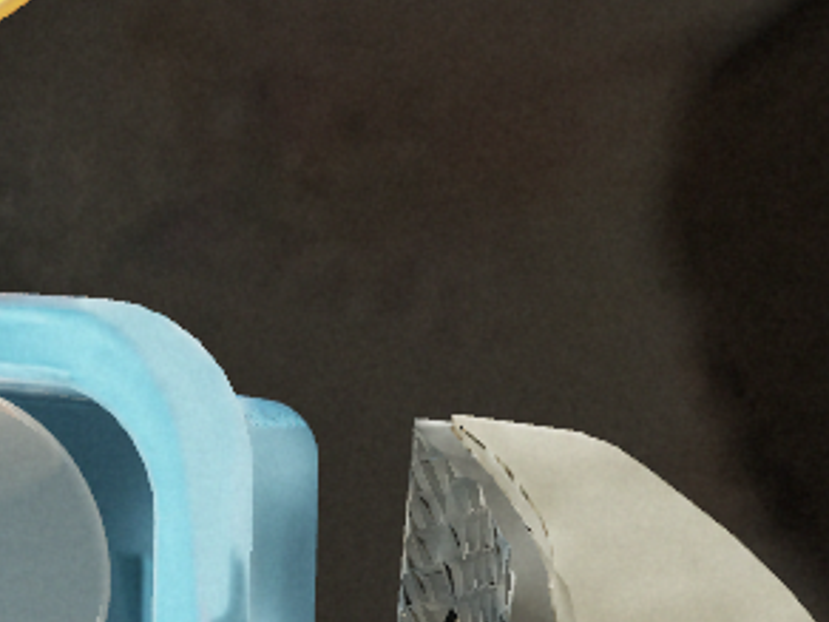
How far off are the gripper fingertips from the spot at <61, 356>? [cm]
3.1cm
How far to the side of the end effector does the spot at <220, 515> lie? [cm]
right by 0.5cm
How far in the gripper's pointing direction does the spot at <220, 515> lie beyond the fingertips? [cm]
1.7cm
